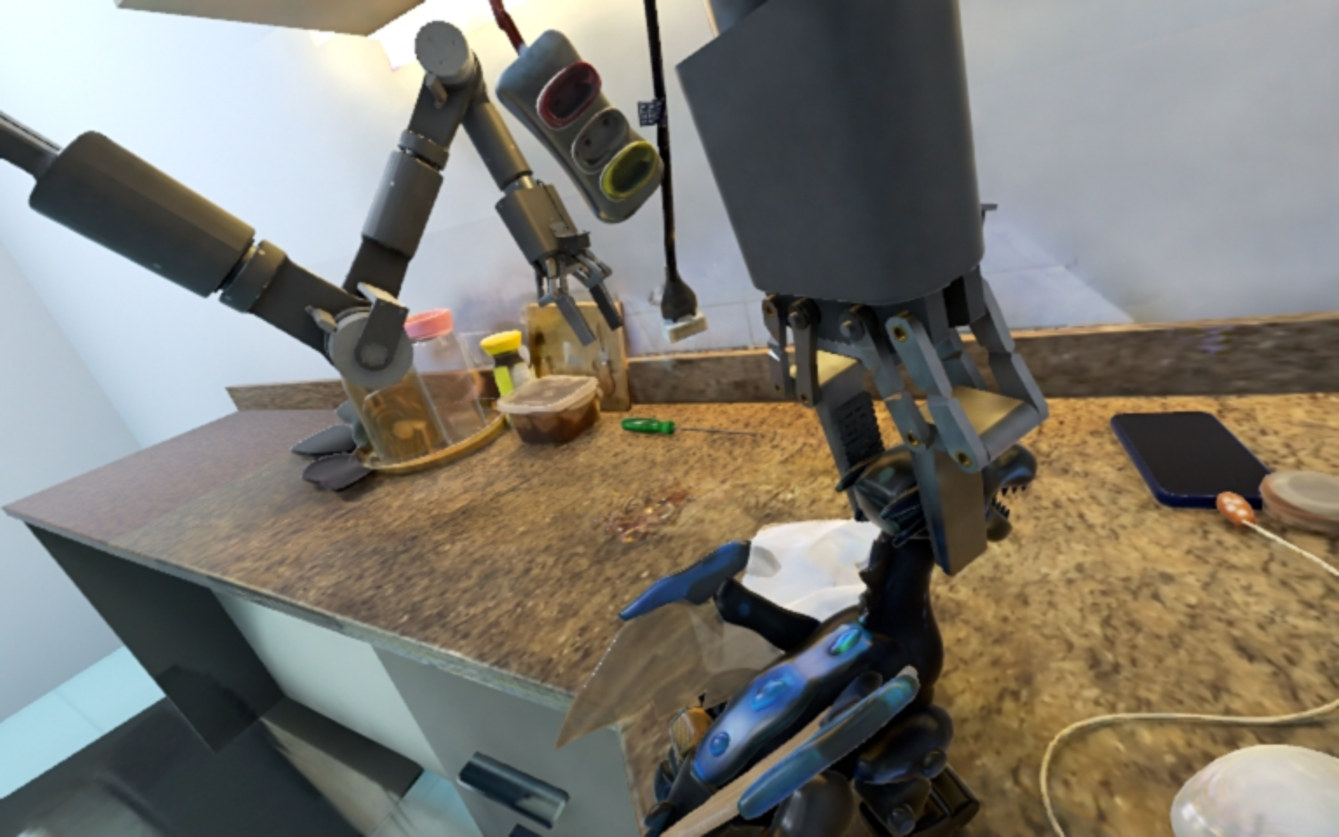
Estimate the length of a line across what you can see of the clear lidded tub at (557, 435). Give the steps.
Real size ≈ 12.8 cm
Edge pixels: (518, 434), (599, 412)
Size in pixels = √((599 - 518)² + (434 - 412)²) = 84 px
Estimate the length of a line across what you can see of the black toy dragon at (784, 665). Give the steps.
Real size ≈ 16.4 cm
Edge pixels: (571, 704), (941, 637)
Size in pixels = √((941 - 571)² + (704 - 637)²) = 376 px
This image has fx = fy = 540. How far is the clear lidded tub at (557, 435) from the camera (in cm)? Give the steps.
Depth = focal length × real size / size in pixels = 540 × 12.8 / 84 = 82.3 cm
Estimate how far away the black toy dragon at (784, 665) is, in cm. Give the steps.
Depth = focal length × real size / size in pixels = 540 × 16.4 / 376 = 23.6 cm
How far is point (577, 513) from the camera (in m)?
0.617
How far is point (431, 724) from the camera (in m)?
0.695
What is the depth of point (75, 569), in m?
1.312
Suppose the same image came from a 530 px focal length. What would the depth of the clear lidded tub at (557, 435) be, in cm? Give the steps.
Depth = focal length × real size / size in pixels = 530 × 12.8 / 84 = 80.8 cm
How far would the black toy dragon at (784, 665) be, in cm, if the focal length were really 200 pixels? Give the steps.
Depth = focal length × real size / size in pixels = 200 × 16.4 / 376 = 8.7 cm
